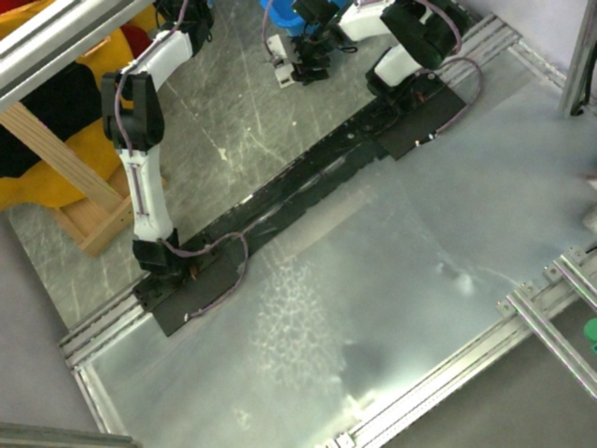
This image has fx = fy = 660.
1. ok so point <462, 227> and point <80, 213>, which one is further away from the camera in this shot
It would be point <80, 213>.
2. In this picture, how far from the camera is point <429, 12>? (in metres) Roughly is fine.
Its depth is about 1.5 meters.
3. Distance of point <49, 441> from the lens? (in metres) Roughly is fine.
It's about 1.0 meters away.
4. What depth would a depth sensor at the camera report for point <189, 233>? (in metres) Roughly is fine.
It's roughly 1.5 meters from the lens.
